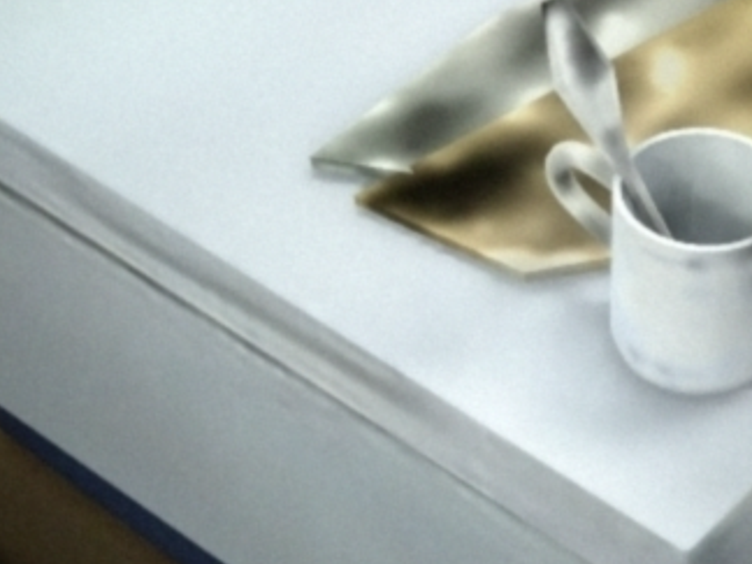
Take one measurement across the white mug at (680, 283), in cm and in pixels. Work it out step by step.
Actual size ≈ 10.1 cm
Endpoints: (664, 132), (693, 394)
Size in pixels = √((693 - 664)² + (394 - 132)²) = 264 px
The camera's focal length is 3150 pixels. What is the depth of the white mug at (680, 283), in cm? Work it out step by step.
Distance from the camera = focal length · actual size / size in pixels = 3150 · 10.1 / 264 = 120.5 cm
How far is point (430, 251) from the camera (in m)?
1.28
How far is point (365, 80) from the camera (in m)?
1.35
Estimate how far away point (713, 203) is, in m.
1.23
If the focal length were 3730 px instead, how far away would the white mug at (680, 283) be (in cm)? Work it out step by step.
Distance from the camera = focal length · actual size / size in pixels = 3730 · 10.1 / 264 = 142.7 cm
